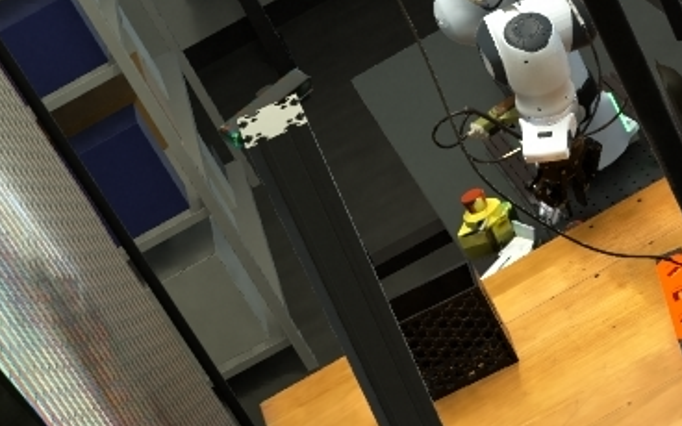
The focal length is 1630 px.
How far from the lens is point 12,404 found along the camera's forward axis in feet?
5.616

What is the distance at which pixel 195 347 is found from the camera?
3565mm

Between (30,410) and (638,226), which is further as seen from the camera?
(638,226)

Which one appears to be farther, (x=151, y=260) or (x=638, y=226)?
(x=151, y=260)

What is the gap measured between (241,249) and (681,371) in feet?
6.827

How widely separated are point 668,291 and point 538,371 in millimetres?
201

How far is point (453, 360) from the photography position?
2262mm

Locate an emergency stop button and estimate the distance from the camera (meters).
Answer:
(490, 221), 2.710 meters

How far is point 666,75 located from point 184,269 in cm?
172.7

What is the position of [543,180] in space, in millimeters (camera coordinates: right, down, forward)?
(301, -48, 2414)

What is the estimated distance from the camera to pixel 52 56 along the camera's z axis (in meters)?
3.765

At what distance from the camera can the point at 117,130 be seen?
12.724ft

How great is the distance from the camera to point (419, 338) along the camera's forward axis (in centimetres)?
216.9

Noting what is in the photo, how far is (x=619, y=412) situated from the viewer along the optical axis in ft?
6.588

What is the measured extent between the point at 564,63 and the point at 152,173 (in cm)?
182.0

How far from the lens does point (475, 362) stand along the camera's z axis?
87.88 inches

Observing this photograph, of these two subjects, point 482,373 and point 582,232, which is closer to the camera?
point 482,373

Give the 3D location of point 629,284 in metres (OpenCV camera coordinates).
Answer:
(0.395, 0.098, 2.225)
